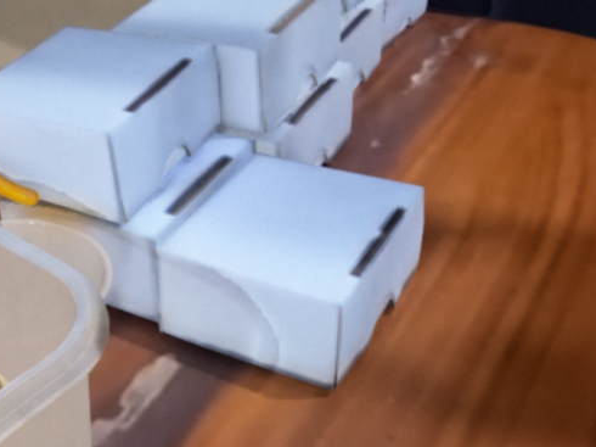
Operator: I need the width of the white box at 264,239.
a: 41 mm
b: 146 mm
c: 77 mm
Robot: c
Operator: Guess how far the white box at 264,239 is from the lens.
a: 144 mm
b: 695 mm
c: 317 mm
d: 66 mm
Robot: c
